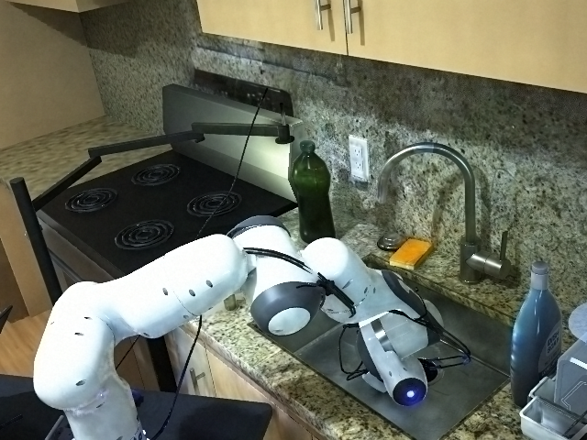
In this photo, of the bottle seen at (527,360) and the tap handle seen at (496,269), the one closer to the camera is the bottle.
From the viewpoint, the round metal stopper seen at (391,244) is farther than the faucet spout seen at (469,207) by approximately 0.26 m.
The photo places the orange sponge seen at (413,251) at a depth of 1.66 m.
